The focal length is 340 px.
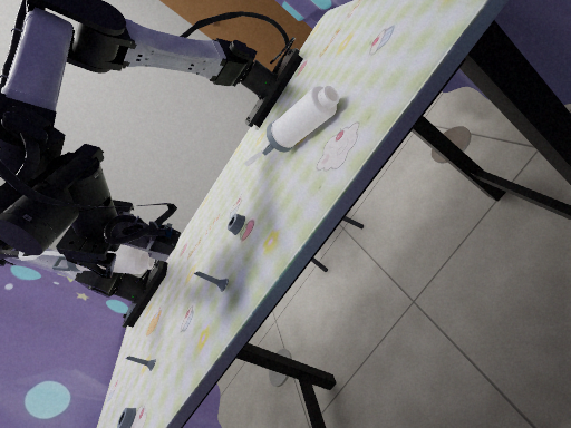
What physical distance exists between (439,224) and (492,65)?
894 mm

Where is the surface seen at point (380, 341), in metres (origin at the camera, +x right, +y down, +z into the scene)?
(0.324, 0.433, 1.156)

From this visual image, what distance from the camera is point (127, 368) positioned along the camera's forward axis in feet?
2.415

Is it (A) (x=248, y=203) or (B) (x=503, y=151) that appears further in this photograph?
(B) (x=503, y=151)

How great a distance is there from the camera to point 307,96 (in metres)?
0.444

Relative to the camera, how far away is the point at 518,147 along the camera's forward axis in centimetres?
107.6

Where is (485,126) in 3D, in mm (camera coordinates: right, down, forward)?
(721, -315, 1227)

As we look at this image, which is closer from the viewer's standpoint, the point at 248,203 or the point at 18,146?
the point at 18,146

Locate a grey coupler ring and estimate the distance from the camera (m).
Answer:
(235, 225), 0.547 m

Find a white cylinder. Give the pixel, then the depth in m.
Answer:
[287, 138], 0.496 m

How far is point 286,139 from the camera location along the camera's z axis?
1.636 feet

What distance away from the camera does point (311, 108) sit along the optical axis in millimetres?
439

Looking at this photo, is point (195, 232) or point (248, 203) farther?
point (195, 232)

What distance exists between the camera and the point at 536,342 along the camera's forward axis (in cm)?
78.9

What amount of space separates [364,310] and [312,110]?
3.344 feet

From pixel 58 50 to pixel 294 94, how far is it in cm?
39.0

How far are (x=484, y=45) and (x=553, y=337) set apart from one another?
727mm

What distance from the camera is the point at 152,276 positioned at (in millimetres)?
874

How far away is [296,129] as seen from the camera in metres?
0.476
